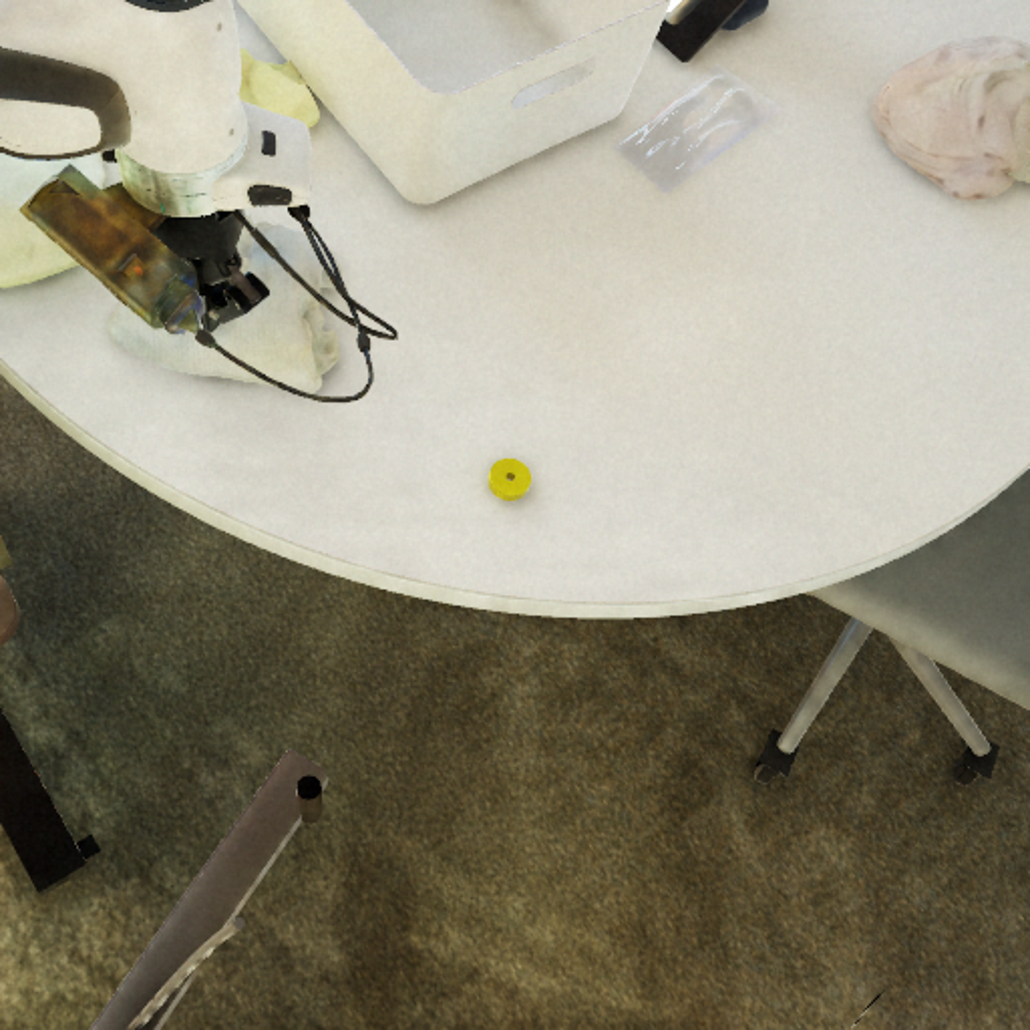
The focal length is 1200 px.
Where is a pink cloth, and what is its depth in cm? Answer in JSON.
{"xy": [976, 151], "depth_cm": 125.2}
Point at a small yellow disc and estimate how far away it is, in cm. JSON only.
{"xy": [503, 489], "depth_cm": 101.3}
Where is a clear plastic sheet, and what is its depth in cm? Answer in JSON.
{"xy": [678, 125], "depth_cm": 124.2}
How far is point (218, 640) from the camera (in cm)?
166.9
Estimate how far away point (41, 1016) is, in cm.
142.7
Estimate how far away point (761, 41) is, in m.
1.336
